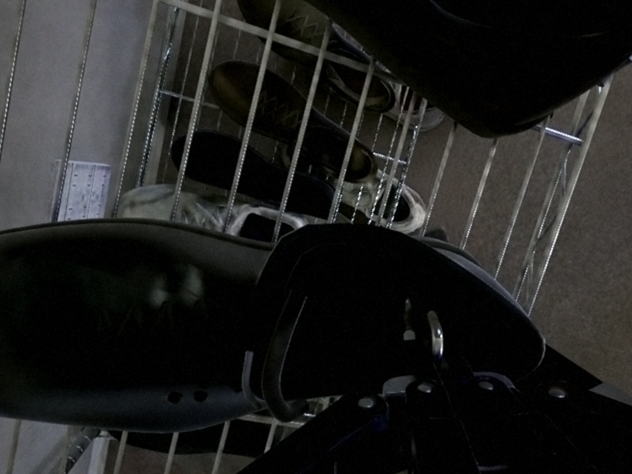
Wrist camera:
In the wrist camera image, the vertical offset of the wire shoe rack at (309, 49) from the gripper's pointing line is six inches up.
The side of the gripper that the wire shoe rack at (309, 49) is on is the left.
